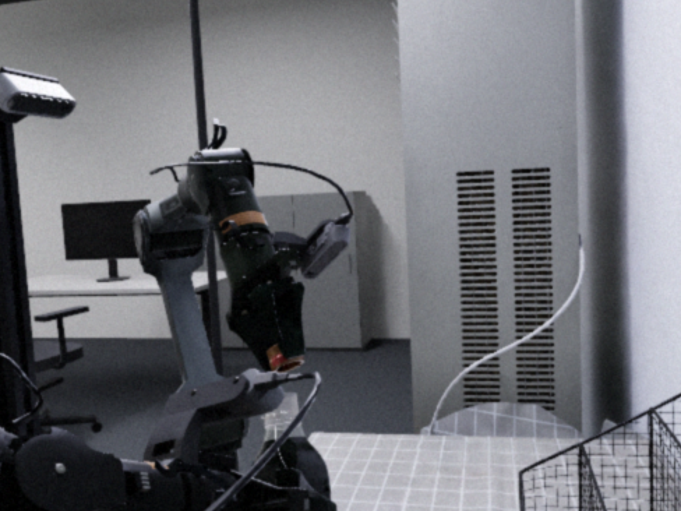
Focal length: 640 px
I need to know: is point (x=196, y=327) nearer the camera than point (x=581, y=145) is?
1. No 2. Yes
2
Depth estimate for point (x=443, y=69), please.
1. 1.8 meters 2. 1.2 meters 3. 0.8 meters 4. 2.6 meters
2
Which has the lower depth value, point (x=200, y=117) or point (x=519, y=78)?
1. point (x=519, y=78) 2. point (x=200, y=117)
1
What is the true 3D distance from point (x=196, y=327) to point (x=519, y=78)?
1. 1.6 meters 2. 0.8 meters 3. 3.2 meters 4. 6.6 meters
2
